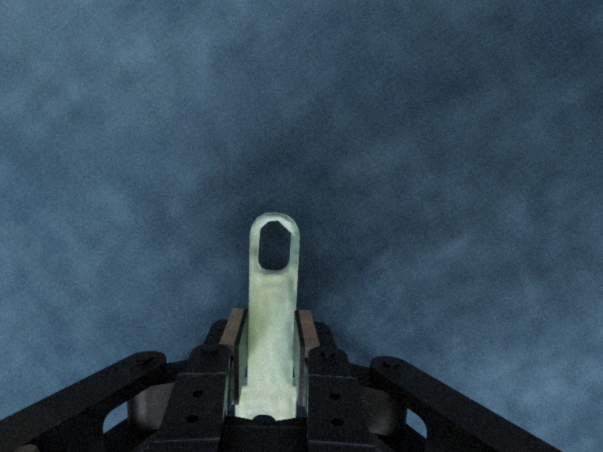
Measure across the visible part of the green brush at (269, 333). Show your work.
Real size: about 8.9 cm
Edge pixels: (265, 414), (276, 212)
Apparent size = sqrt((276 - 265)^2 + (414 - 212)^2) = 202 px
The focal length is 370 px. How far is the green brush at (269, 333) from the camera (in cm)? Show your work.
Depth = focal length * real size / apparent size = 370 * 8.9 / 202 = 16.3 cm
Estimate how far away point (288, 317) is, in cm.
15.5
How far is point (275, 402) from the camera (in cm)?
16.4
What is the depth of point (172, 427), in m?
0.073
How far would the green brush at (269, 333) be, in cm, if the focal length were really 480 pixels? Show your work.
Depth = focal length * real size / apparent size = 480 * 8.9 / 202 = 21.1 cm
